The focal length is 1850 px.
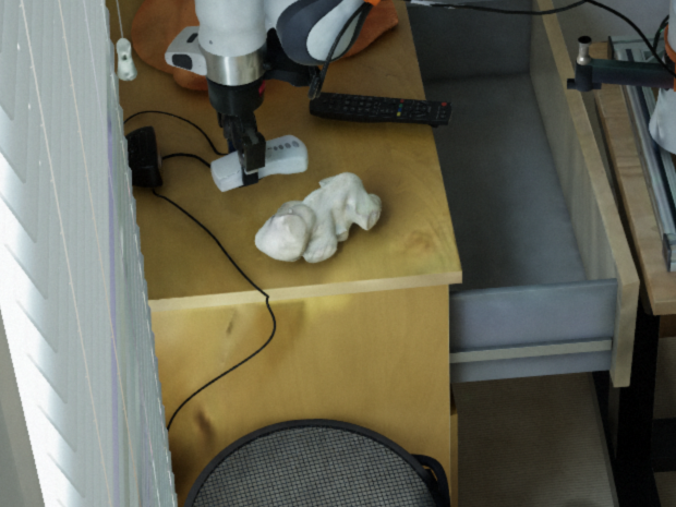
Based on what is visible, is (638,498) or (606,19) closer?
(638,498)

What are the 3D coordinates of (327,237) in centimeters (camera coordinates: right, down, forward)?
(-1.4, -2.2, 250.0)

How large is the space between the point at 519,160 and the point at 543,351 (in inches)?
19.59

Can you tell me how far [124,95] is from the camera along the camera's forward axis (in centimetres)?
282.9

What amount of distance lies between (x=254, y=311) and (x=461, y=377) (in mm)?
346

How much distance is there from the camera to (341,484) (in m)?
2.649

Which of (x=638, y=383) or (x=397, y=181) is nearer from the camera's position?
(x=397, y=181)

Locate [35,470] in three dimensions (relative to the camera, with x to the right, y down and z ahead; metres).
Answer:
(-0.196, 0.140, 1.197)

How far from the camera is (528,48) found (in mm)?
3184

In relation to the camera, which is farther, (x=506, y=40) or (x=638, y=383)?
(x=506, y=40)

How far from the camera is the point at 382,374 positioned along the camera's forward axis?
260.4 cm

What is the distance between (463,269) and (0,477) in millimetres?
1780

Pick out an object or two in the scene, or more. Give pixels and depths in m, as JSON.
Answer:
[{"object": "black remote control", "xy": [395, 107], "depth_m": 2.732}, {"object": "white remote control", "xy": [284, 148], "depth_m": 2.527}, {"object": "white fluffy toy", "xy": [315, 225], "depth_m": 2.492}]

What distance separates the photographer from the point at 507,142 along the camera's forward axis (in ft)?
10.077

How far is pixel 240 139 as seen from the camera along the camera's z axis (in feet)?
8.070

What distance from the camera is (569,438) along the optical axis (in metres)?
3.273

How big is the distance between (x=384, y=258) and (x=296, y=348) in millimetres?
178

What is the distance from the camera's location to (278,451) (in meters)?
2.644
